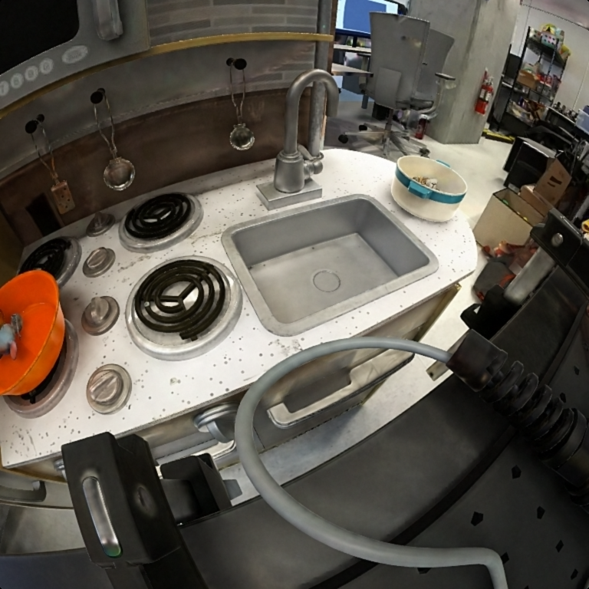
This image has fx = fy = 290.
Between the tap spout at column 296, row 93 and the sink at column 307, row 268, the one closer to the camera is the tap spout.
The depth of the white bowl at column 405, row 192 is 15.6 inches.
In terms of distance to the camera, between the open carton at column 492, row 233 and the grey cable at column 297, row 511 the larger belongs to the open carton.
Weighing pixel column 464, row 551 against the chair at column 397, row 82 for camera distance, the nearer is pixel column 464, row 551.
Pixel column 226, row 27 lies at roughly 10.6 inches from the camera.
From the lens, pixel column 34, row 326 is about 9.4 inches away.
Of pixel column 429, row 372 and pixel column 33, row 429, the one with the larger depth is pixel column 429, row 372.
